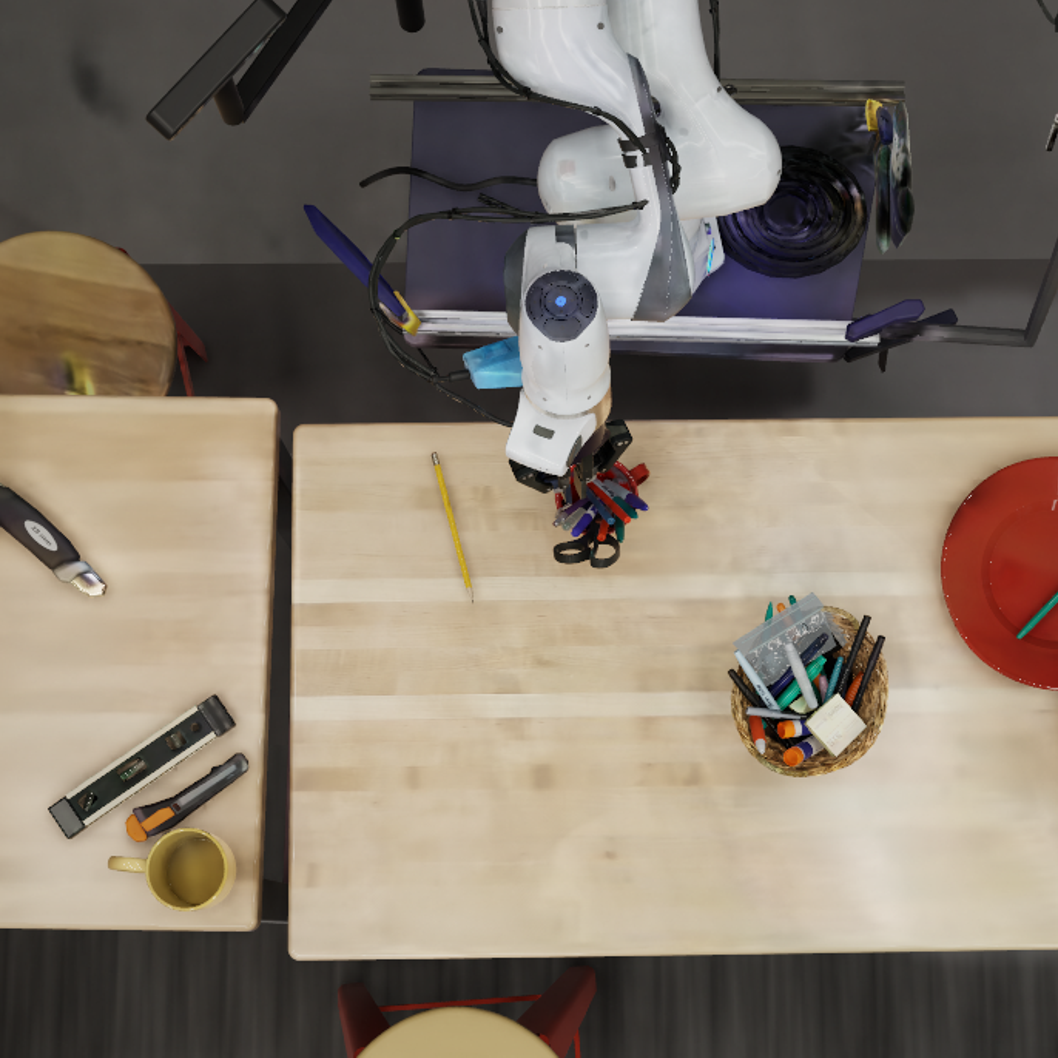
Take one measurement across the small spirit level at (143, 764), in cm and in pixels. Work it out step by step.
Physical size: about 22.0 cm
Opposite edges: (57, 824), (226, 708)
Size in the image = sqrt((226 - 57)^2 + (824 - 708)^2) = 205 px
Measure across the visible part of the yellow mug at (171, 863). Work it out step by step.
Physical size: about 8.4 cm
Opposite edges: (160, 837), (192, 911)
Size in the image = sqrt((192 - 160)^2 + (911 - 837)^2) = 81 px
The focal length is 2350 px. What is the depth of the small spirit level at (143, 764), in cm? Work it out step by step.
Distance from the camera = focal length * physical size / size in the image = 2350 * 22.0 / 205 = 252.2 cm
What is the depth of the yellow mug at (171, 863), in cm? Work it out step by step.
Distance from the camera = focal length * physical size / size in the image = 2350 * 8.4 / 81 = 243.7 cm
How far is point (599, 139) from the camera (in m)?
2.420
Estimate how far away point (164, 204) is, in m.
3.691
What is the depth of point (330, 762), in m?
2.597
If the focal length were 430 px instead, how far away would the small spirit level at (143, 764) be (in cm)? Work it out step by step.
Distance from the camera = focal length * physical size / size in the image = 430 * 22.0 / 205 = 46.1 cm
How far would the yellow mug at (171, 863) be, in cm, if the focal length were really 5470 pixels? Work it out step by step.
Distance from the camera = focal length * physical size / size in the image = 5470 * 8.4 / 81 = 567.3 cm
